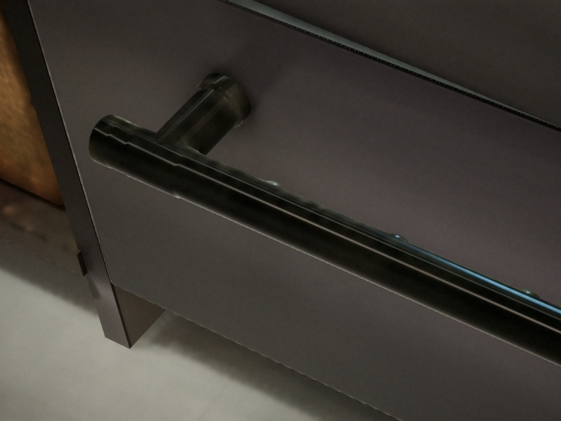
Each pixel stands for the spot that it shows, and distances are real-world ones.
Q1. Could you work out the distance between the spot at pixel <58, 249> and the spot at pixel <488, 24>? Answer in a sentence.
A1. The straight-line distance between the spot at pixel <58, 249> and the spot at pixel <488, 24> is 27.6 centimeters.

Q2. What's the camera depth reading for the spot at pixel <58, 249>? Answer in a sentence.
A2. Looking through the camera, the spot at pixel <58, 249> is about 83.4 centimeters away.

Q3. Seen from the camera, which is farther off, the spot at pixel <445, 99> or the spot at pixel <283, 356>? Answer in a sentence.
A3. In this photo, of the spot at pixel <445, 99> and the spot at pixel <283, 356>, the more distant one is the spot at pixel <283, 356>.

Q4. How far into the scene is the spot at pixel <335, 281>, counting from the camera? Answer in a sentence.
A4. The spot at pixel <335, 281> lies at roughly 73.1 centimeters from the camera.

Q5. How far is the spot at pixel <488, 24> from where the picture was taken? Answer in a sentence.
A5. The z-distance from the camera to the spot at pixel <488, 24> is 60.0 centimeters.

